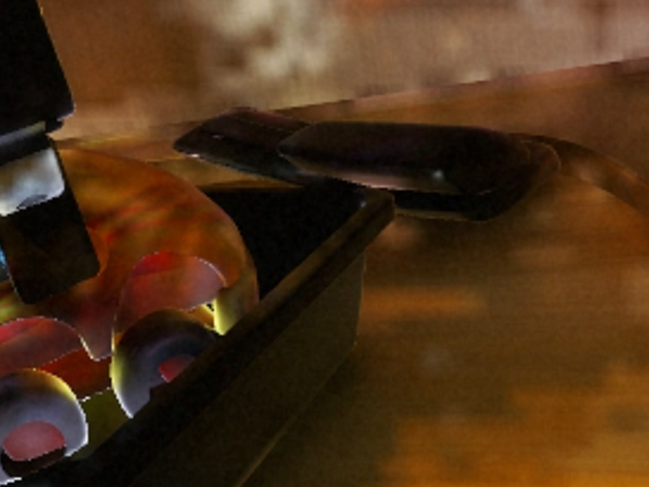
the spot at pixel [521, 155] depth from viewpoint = 0.358m
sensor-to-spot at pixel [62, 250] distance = 0.201m
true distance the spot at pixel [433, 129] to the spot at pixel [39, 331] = 0.206m
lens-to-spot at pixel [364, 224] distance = 0.240m
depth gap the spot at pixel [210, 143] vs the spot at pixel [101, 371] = 0.204m
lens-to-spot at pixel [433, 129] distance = 0.369m
